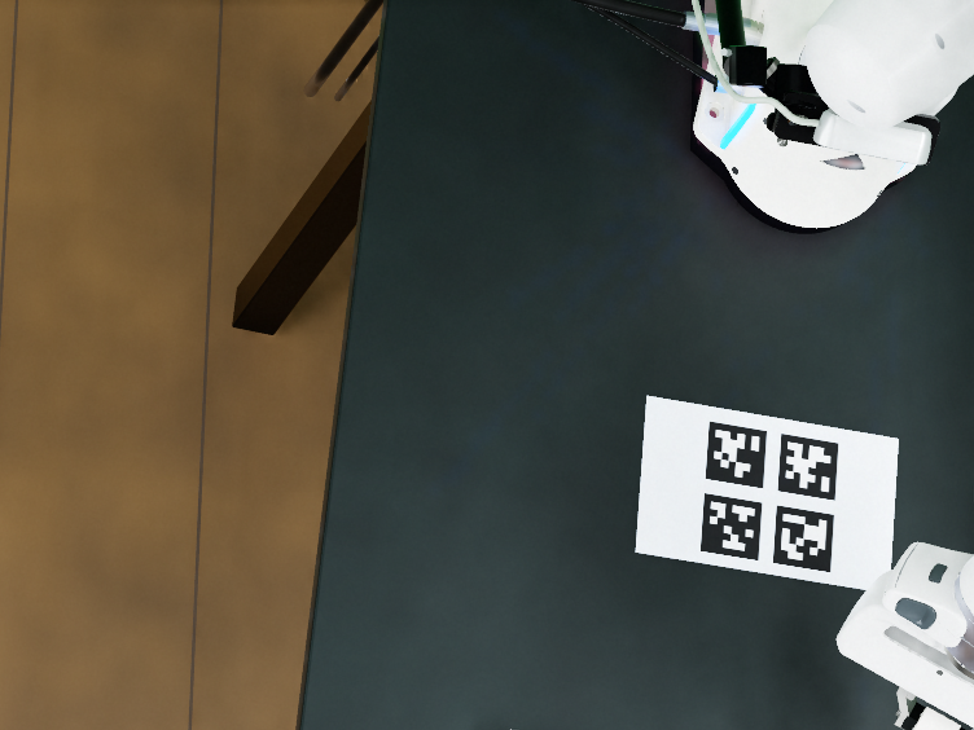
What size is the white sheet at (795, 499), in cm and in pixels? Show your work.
True size ~ 20.9 cm
Endpoints: (641, 474), (893, 515)
Apparent size = sqrt((893 - 641)**2 + (515 - 474)**2) = 255 px
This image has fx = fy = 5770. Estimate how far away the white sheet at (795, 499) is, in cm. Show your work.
Distance = focal length * true size / apparent size = 5770 * 20.9 / 255 = 472.9 cm
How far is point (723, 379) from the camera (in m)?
4.563
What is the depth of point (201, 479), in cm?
519.8
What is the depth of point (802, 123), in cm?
430.4
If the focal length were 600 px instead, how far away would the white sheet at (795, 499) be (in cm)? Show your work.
Distance = focal length * true size / apparent size = 600 * 20.9 / 255 = 49.2 cm
